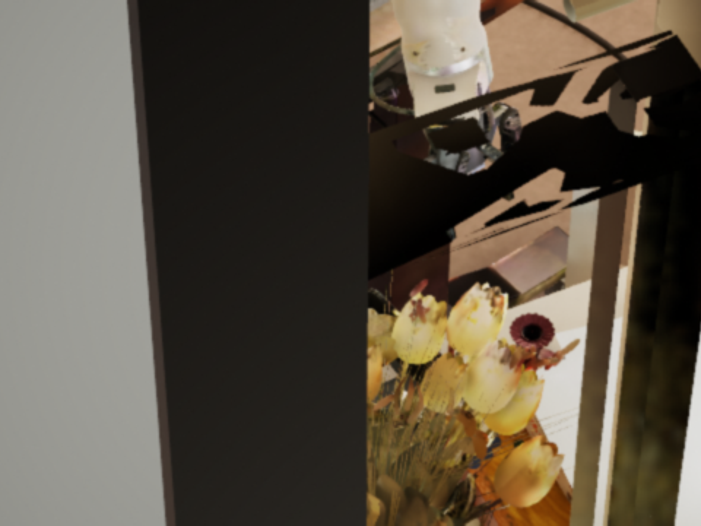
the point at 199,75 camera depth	2.00 m
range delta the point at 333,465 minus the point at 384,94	-1.04 m
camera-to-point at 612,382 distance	3.22 m
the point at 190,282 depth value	2.15 m
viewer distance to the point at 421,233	2.27 m
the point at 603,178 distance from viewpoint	2.30 m
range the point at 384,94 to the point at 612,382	0.41 m
